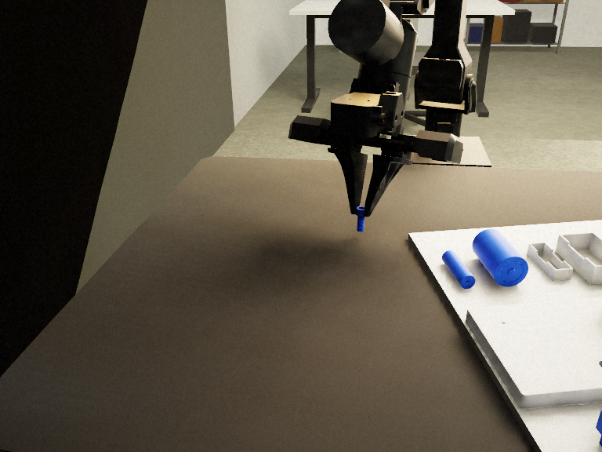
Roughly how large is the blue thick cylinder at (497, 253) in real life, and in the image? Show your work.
True size ≈ 6.5 cm
Endpoints: (481, 231), (519, 282)
Size in the image = √((519 − 481)² + (282 − 231)²) = 64 px
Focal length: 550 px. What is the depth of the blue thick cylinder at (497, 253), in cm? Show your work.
Depth = focal length × true size / size in the image = 550 × 6.5 / 64 = 55.9 cm
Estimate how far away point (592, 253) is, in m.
0.58
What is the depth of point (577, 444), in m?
0.36
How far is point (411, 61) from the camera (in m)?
0.59
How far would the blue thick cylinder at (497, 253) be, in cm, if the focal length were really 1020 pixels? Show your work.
Depth = focal length × true size / size in the image = 1020 × 6.5 / 64 = 103.6 cm
